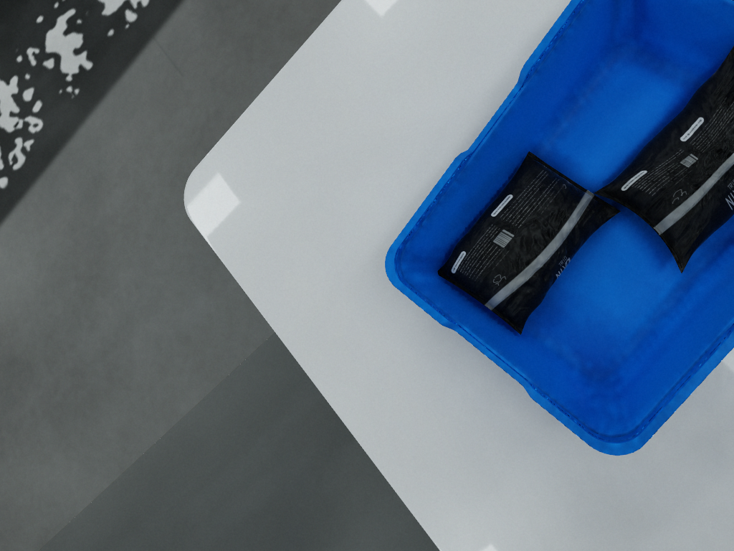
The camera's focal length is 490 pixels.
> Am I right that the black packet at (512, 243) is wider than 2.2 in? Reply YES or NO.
YES
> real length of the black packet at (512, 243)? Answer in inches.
roughly 5.2 in
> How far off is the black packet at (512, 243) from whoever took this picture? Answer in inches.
roughly 16.2 in
